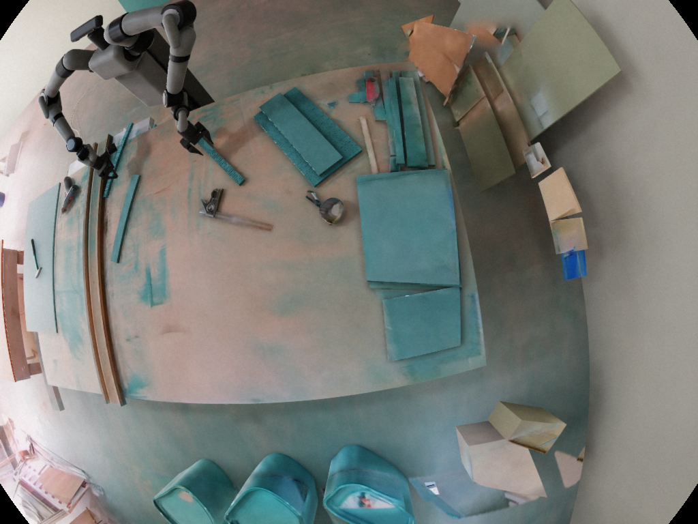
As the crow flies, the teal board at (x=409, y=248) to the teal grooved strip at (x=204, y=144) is eighty-seven centimetres.
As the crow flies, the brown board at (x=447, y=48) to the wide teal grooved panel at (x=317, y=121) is one hundred twenty-eight centimetres.
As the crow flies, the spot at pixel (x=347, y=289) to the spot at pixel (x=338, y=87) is seventy-seven centimetres.
